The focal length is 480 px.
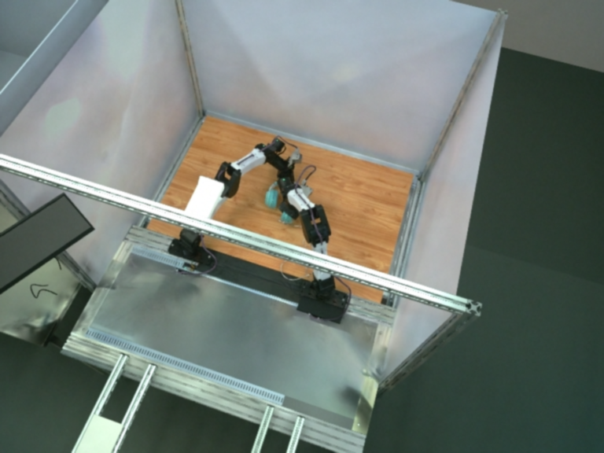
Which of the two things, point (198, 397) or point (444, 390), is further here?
point (444, 390)

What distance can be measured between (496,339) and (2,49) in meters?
3.227

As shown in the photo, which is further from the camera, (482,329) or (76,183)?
(482,329)

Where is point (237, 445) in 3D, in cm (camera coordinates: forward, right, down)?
(248.0, -33.4, 112.8)

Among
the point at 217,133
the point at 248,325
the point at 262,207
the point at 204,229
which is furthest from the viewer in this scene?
the point at 217,133

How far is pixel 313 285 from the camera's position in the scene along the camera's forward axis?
196.0cm

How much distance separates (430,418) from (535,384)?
0.642 m

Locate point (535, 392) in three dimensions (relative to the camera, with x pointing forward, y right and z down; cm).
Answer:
(266.9, 129.7, 92.2)

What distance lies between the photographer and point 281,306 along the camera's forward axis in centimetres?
204.2

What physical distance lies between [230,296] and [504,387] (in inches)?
65.76

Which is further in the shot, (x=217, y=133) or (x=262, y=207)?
(x=217, y=133)

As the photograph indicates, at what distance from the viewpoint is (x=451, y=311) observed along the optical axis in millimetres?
1039

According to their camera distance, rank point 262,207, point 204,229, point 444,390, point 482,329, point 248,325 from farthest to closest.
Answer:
point 482,329 → point 444,390 → point 262,207 → point 248,325 → point 204,229

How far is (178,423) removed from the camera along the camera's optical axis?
251.6 centimetres

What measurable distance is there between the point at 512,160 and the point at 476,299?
1.129 m

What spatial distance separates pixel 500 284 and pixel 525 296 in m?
0.161

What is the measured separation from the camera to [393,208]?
90.53 inches

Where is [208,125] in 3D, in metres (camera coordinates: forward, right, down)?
(2.482, -0.480, -0.521)

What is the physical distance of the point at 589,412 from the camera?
8.637 ft

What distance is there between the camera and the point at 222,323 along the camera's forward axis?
1.997m

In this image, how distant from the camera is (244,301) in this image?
2.045 m

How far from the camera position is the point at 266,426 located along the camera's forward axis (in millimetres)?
1794

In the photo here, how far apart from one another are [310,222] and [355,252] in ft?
1.586
